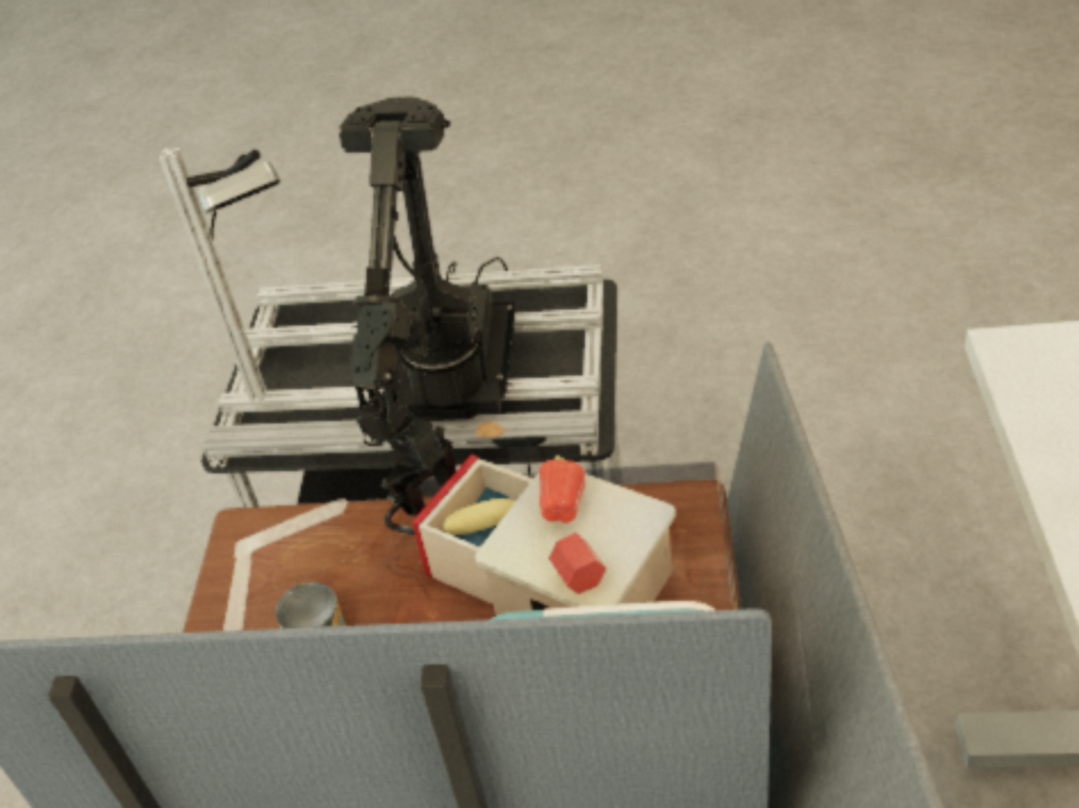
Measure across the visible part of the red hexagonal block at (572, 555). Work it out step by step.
True size ≈ 5.3 cm
Edges: (561, 539), (593, 586)
Apparent size = √((593 - 561)² + (586 - 539)²) = 57 px
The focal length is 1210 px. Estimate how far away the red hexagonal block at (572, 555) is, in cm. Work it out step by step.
Distance from the camera = focal length · true size / apparent size = 1210 · 5.3 / 57 = 112.5 cm
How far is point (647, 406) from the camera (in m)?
2.417
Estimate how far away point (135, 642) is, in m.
0.959
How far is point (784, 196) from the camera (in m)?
2.846
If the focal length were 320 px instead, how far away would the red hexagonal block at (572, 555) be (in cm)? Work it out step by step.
Distance from the camera = focal length · true size / apparent size = 320 · 5.3 / 57 = 29.8 cm
